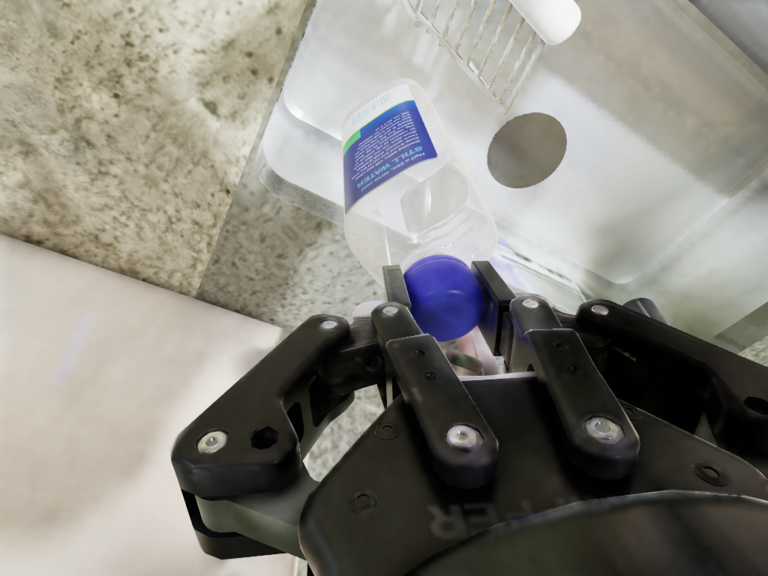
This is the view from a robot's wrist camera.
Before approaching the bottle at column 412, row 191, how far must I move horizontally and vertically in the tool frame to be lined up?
0.3 inches to the left / 1.4 inches up
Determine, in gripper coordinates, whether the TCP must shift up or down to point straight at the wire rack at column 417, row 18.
Up
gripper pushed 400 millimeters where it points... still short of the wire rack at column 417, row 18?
No
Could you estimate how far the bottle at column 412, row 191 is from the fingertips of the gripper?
Around 1.5 inches
